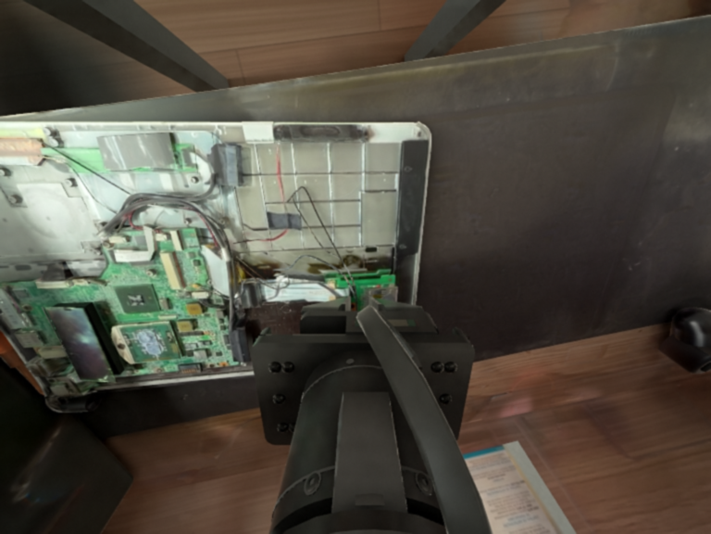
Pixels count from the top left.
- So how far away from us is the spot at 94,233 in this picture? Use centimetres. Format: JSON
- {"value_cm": 17.7}
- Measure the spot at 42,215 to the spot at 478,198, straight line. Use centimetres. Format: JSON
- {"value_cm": 33.0}
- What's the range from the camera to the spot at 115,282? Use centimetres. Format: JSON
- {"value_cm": 18.6}
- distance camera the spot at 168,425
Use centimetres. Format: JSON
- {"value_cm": 27.5}
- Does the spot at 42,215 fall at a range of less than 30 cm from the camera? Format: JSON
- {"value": true}
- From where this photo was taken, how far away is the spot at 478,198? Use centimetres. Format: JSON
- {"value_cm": 21.2}
